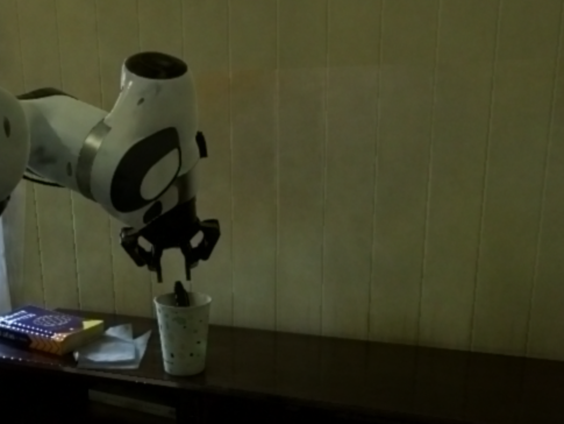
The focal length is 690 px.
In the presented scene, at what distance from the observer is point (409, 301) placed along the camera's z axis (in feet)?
3.849

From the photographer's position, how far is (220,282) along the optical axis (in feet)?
4.137

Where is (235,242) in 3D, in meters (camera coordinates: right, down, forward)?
(-0.087, 0.059, 1.241)

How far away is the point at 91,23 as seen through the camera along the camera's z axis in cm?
125.3

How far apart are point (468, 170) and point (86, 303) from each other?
75.6 centimetres

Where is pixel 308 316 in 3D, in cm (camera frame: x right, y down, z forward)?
(4.4, 18.9, 122.5)

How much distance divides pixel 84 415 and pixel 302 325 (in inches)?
16.32

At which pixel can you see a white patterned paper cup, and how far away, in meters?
(190, 338), 0.993 meters

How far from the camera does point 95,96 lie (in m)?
1.272

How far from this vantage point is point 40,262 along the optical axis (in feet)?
4.470

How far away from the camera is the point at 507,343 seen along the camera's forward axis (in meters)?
1.141

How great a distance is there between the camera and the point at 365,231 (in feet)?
3.858

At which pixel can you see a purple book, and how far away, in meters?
[21, 320], 1.156 meters

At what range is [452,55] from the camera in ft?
3.618
